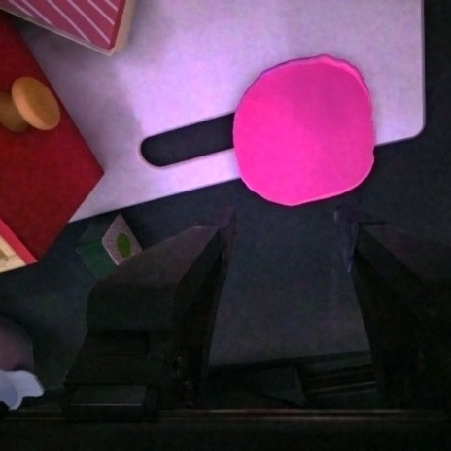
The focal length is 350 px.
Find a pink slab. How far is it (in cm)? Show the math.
Position in the image: (278, 139)
Opposite edges: (291, 60), (315, 200)
Span in pixels = √((315 - 291)² + (200 - 60)²) = 142 px
Actual span ≈ 8.9 cm
Depth = focal length × actual span / span in pixels = 350 × 8.9 / 142 = 21.9 cm
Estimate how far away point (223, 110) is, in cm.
21.0
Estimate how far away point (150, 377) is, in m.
0.07
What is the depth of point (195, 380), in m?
0.11
